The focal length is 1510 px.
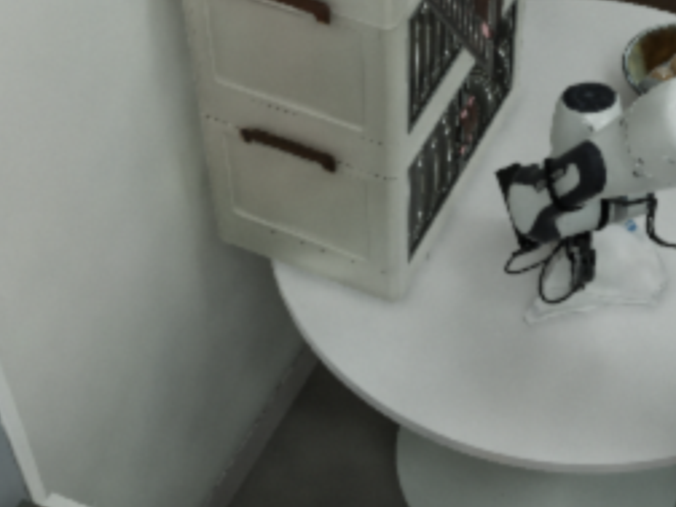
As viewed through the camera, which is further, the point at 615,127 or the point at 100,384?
the point at 100,384

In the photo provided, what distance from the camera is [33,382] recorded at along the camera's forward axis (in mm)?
1978

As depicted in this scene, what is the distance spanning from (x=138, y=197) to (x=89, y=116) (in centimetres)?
21.7

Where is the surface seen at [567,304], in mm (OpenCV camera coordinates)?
(327, 73, 2151)

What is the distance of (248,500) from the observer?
2.831m

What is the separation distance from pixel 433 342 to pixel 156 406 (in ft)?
1.633

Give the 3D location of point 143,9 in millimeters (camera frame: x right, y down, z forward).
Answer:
(-244, -306, 1905)

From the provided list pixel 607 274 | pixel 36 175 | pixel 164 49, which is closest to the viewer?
pixel 36 175

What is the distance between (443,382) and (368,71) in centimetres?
48.8

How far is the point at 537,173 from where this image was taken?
5.915 ft

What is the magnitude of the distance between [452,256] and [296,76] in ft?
1.481

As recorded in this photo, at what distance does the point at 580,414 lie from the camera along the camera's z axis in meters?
2.046

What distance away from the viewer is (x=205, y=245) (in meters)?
2.330

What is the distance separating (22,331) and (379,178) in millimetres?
496

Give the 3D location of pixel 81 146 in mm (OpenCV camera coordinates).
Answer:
(-318, -133, 1882)

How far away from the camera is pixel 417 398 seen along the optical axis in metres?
2.073

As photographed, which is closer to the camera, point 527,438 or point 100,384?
point 527,438

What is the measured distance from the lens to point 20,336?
1.905 metres

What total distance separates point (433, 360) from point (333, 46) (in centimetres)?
50.8

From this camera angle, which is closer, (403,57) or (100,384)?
(403,57)

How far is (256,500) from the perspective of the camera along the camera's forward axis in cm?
283.0

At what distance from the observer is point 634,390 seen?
206.6 centimetres

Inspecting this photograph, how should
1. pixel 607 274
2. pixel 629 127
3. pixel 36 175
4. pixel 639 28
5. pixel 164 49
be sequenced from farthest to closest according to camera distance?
pixel 639 28, pixel 607 274, pixel 164 49, pixel 36 175, pixel 629 127
